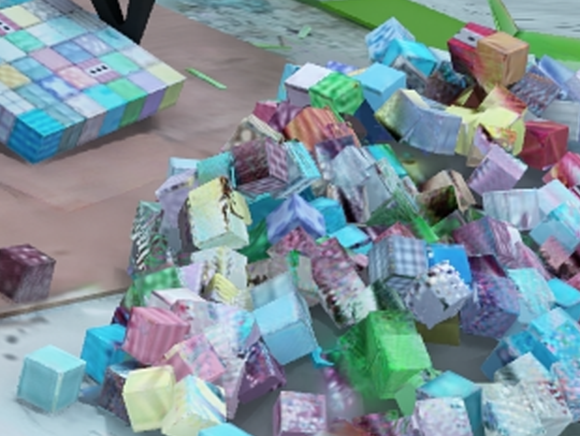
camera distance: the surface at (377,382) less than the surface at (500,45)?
yes

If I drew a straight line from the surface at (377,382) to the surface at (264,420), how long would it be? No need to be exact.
Best guess: 2in.

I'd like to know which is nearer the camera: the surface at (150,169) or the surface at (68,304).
The surface at (68,304) is the nearer one.

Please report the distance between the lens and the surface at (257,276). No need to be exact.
About 43in.

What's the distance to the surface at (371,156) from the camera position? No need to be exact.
The camera is 47in from the surface at (371,156).

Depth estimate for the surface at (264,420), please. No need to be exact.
I'd say 41in.

